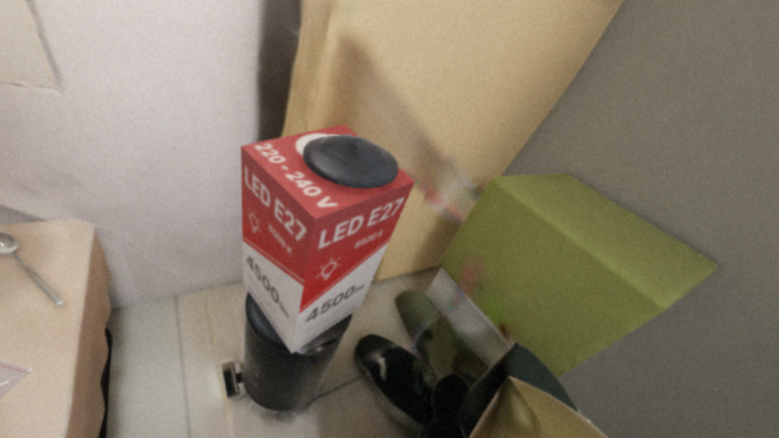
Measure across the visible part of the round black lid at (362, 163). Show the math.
Actual size ≈ 10.3 cm
Endpoints: (303, 149), (397, 172)
Size in pixels = sqrt((397 - 303)^2 + (172 - 149)^2) = 97 px
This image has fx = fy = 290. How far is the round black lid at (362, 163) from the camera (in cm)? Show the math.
Depth = focal length * actual size / size in pixels = 290 * 10.3 / 97 = 30.8 cm
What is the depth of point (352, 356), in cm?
67.4
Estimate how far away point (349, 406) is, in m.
0.593
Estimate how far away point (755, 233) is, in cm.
46.0
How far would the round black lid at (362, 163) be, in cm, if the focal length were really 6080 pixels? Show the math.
Depth = focal length * actual size / size in pixels = 6080 * 10.3 / 97 = 645.6 cm
